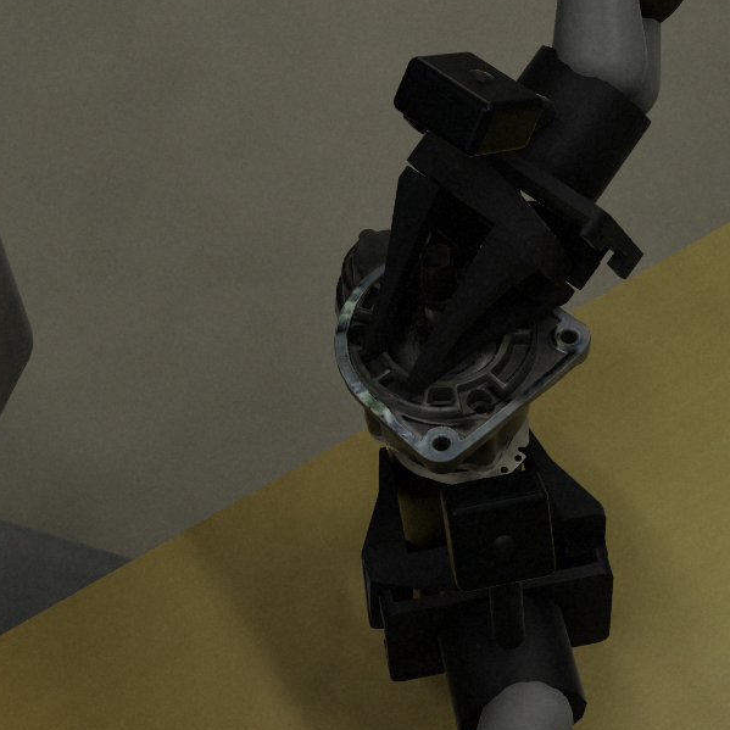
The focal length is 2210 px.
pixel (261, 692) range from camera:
106.7 cm
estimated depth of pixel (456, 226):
93.3 cm
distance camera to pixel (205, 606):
109.4 cm
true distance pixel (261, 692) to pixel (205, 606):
5.5 cm
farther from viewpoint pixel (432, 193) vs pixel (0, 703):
pixel (0, 703)
